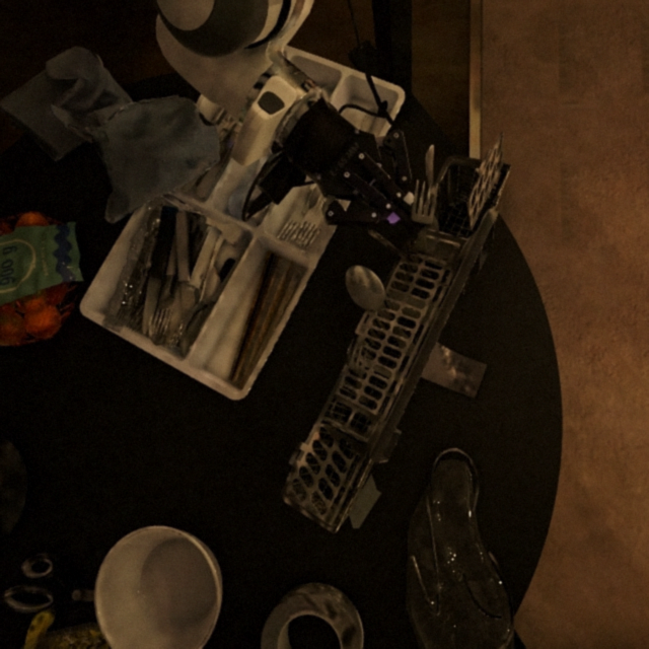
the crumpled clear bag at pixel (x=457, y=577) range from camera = 62.8 cm
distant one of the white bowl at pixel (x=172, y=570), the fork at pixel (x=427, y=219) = The white bowl
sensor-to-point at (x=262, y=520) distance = 71.1 cm
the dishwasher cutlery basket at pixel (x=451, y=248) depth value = 63.8 cm
